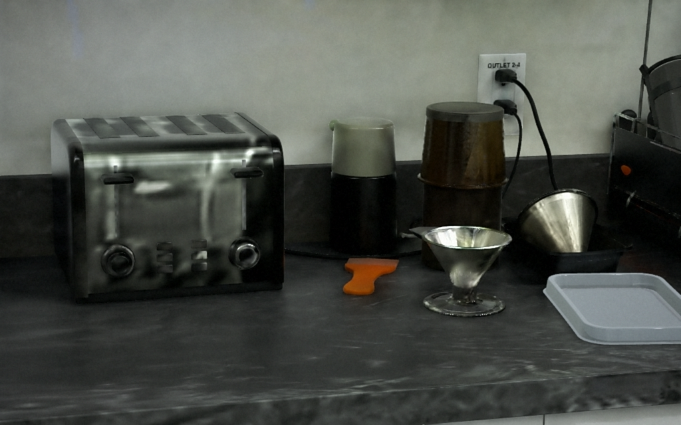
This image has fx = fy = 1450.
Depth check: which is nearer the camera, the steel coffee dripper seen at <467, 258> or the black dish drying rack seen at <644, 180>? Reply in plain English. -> The steel coffee dripper is closest.
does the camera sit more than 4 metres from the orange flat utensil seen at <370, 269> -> no
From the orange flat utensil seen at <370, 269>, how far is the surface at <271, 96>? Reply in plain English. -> Just about 0.3 metres.
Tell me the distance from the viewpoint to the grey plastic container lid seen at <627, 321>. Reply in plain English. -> The depth is 1.7 metres.
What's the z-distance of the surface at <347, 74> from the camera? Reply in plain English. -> I'd estimate 2.0 metres.
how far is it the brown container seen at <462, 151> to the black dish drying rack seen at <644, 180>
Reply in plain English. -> Approximately 0.3 metres.
